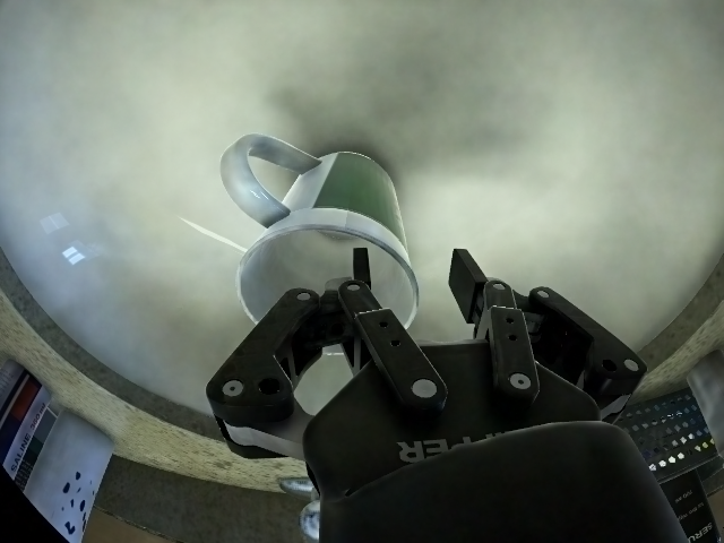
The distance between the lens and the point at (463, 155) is 22.4 cm.
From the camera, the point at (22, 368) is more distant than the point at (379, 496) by 14.7 cm.
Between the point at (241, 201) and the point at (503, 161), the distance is 17.7 cm.
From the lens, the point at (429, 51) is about 17.5 cm away.
